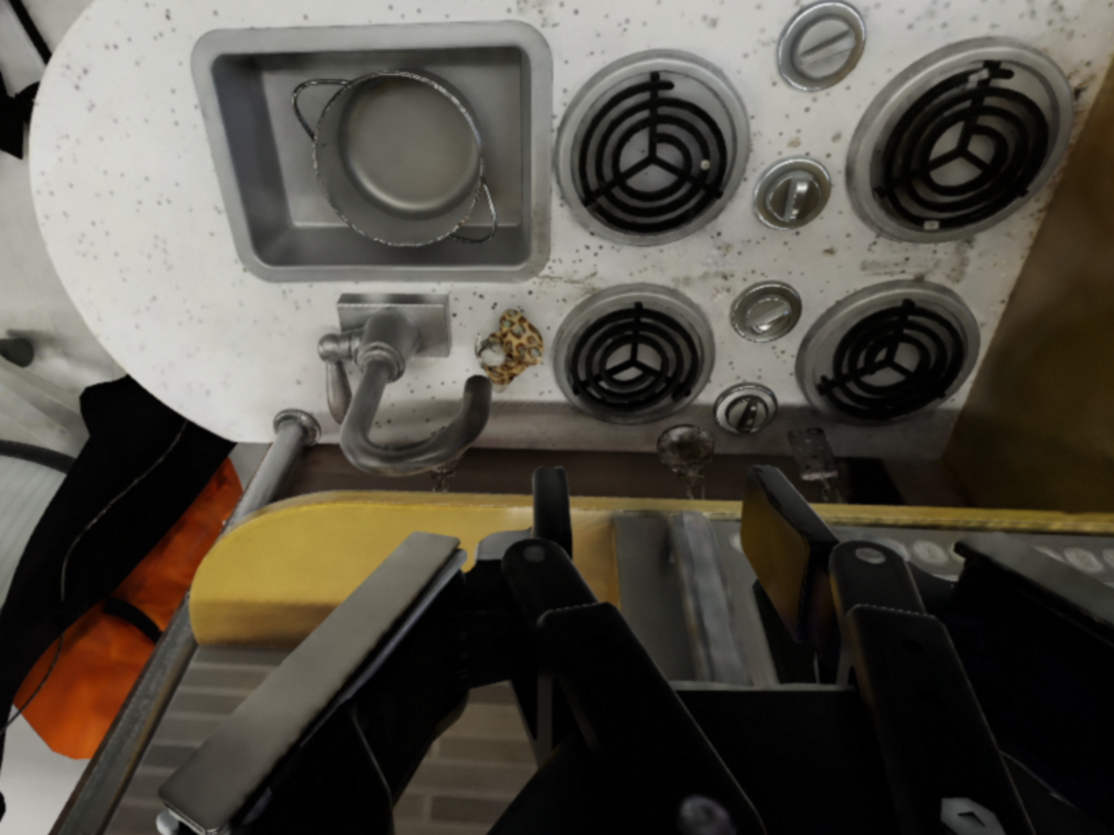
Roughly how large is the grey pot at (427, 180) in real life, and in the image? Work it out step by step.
Physical size ~ 13.5 cm
Opposite edges: (382, 70), (406, 246)
Size in pixels = sqrt((406 - 382)**2 + (246 - 70)**2) = 178 px
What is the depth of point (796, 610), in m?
0.131
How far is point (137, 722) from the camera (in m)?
0.398
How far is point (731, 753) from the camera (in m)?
0.082
